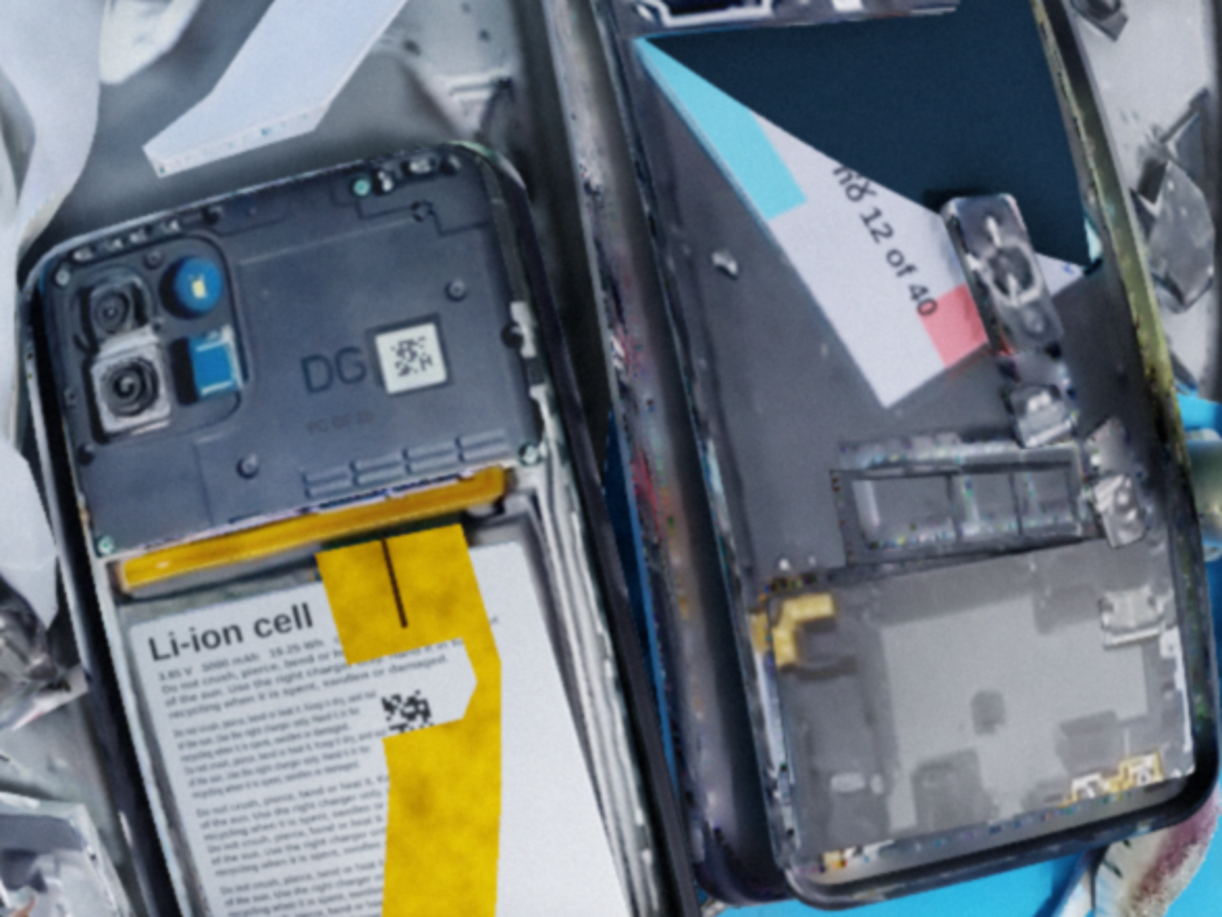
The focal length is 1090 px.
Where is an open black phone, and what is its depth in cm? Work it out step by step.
Position in the image: (441, 560)
Edges: (135, 748), (610, 638)
Apparent size = √((610 - 135)² + (748 - 638)²) = 488 px
Actual size ≈ 7.4 cm
Depth = focal length × actual size / apparent size = 1090 × 7.4 / 488 = 16.5 cm
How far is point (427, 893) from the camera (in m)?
0.160
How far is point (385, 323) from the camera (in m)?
0.154
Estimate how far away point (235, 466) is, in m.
0.155
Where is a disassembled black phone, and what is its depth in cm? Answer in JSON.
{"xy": [1056, 714], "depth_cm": 15.7}
